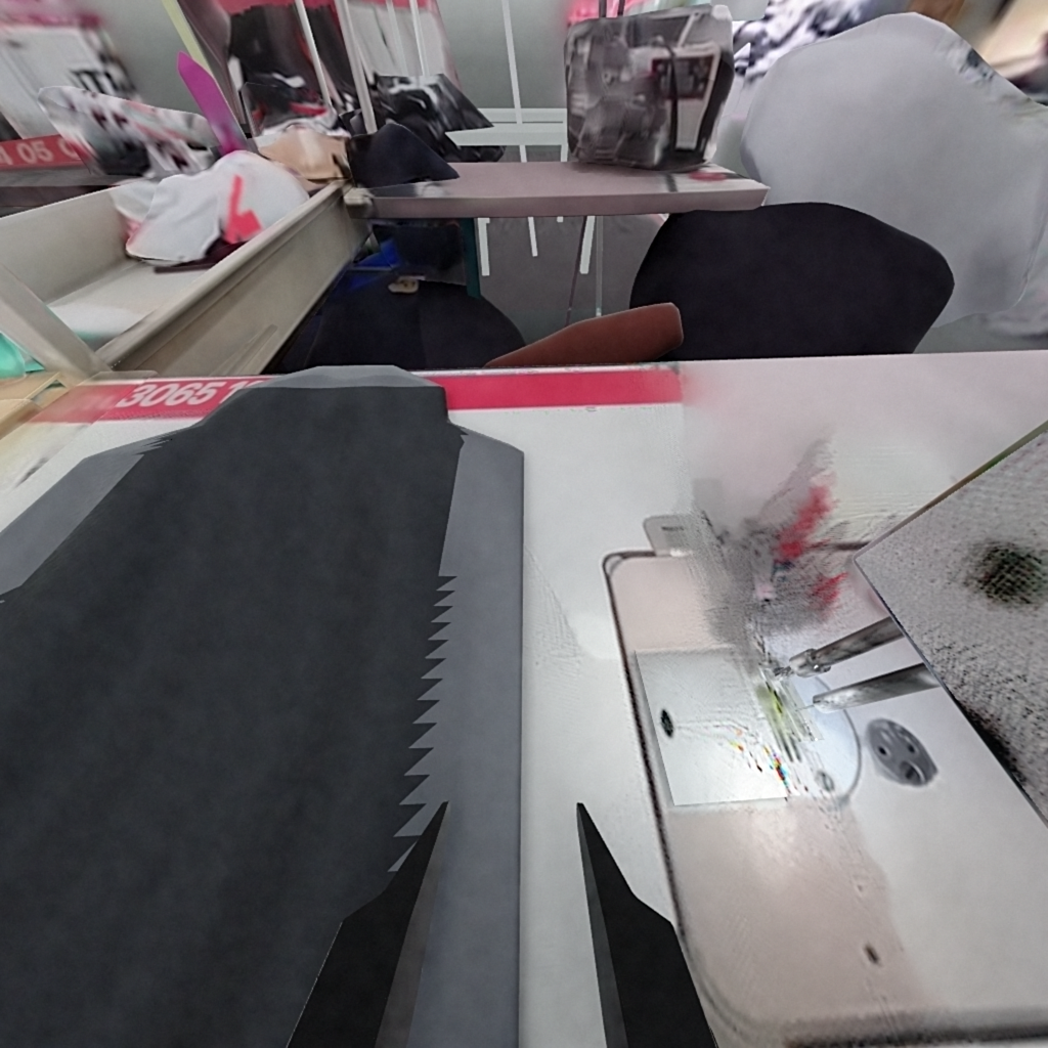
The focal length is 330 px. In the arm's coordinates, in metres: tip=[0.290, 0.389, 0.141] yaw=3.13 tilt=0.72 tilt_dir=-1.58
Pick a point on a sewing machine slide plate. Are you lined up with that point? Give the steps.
Sewing machine slide plate: pixel (731, 763)
Spot straight below the gripper: (516, 796)
Error right in the picture ≈ 0.095 m
Error up in the picture ≈ 0.011 m
Picture right, in the arm's axes = (cos(yaw), sin(yaw)) = (cos(3.13), sin(3.13)) = (-1.000, 0.012)
Picture up, in the arm's axes = (-sin(yaw), cos(yaw)) = (-0.012, -1.000)
Move = error right × picture right + error up × picture up = 0.095 × (-1.000, 0.012) + 0.011 × (-0.012, -1.000) = (-0.095, -0.010) m
Target = tip + move = (0.290, 0.389) + (-0.095, -0.010) = (0.195, 0.379) m
Length of the move = √((-0.095)² + (-0.010)²) = 0.096 m
Lined up (within 0.02 m)? 0.096 ≥ 0.02, so no
